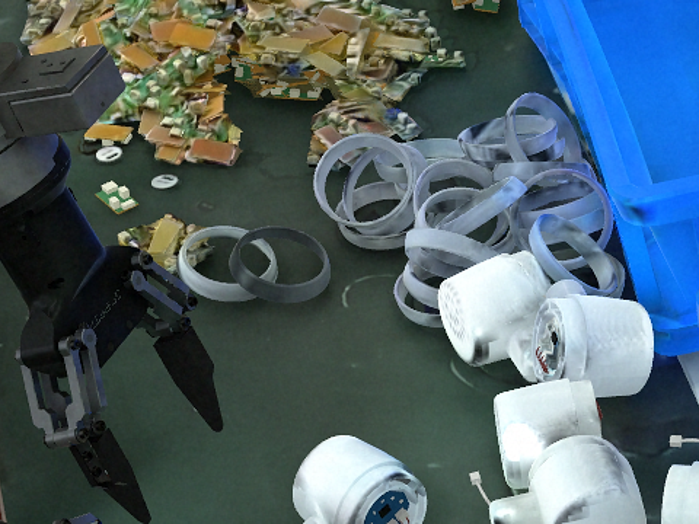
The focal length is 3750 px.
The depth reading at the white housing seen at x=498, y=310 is 2.19 meters.
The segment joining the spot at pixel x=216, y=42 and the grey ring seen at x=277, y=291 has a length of 0.26 meters.
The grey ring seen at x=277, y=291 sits 2.28 meters from the camera.
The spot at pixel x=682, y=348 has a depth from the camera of 2.19 meters.
